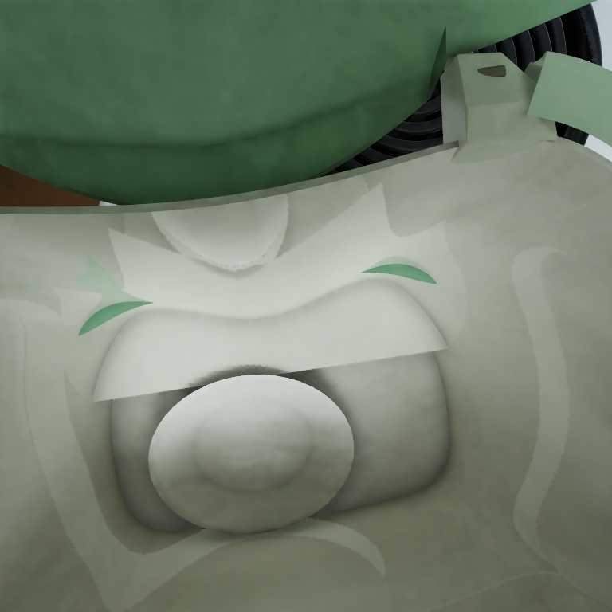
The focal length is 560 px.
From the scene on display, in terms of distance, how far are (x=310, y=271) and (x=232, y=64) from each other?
117mm

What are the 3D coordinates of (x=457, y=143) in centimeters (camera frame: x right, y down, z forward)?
(3.7, -3.9, 13.5)

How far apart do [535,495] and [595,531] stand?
0.139 feet

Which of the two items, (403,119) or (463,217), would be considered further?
(463,217)

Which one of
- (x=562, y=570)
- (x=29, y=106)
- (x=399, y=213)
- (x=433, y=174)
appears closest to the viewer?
(x=29, y=106)

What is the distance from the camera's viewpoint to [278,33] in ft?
0.387

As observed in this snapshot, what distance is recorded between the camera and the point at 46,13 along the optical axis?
11.0cm

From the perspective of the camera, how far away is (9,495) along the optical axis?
244mm

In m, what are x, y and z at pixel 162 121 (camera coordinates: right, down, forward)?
(-0.033, -0.042, 0.128)

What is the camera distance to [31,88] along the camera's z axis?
12.1 centimetres

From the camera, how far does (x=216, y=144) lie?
13.4 centimetres

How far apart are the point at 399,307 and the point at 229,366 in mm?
106

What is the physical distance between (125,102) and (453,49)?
0.250 feet

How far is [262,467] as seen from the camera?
342 millimetres

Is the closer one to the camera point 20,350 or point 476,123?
point 476,123

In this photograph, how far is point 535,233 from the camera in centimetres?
18.8

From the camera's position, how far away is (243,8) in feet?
0.372
